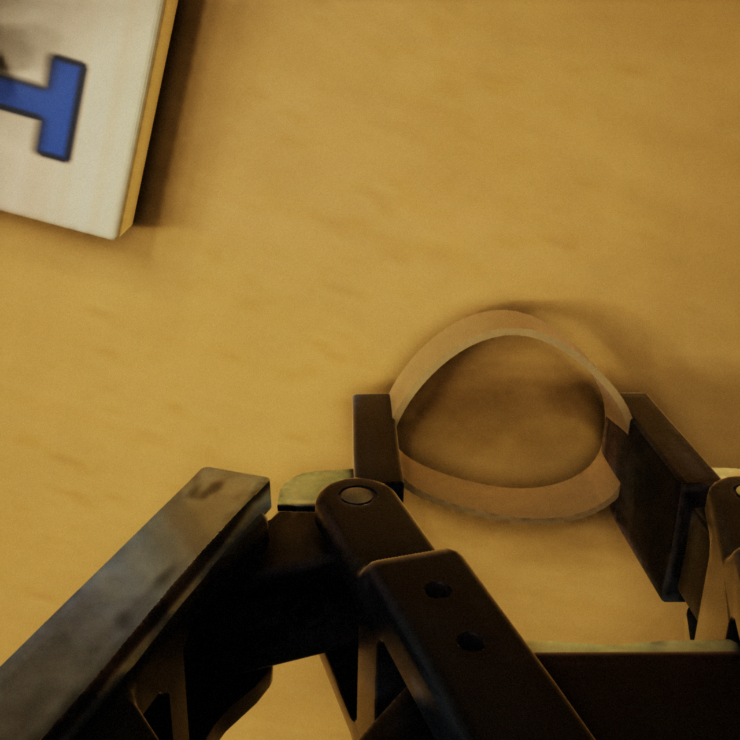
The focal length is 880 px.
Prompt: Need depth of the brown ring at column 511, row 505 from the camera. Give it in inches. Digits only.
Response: 6.6

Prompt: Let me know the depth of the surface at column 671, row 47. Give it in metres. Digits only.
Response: 0.153

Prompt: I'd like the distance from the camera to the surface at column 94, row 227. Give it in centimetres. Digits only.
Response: 14.6

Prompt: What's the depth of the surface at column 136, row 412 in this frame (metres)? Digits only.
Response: 0.173

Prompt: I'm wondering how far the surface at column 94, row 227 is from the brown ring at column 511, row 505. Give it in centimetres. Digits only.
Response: 9.1

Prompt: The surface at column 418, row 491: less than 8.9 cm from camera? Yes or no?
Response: No

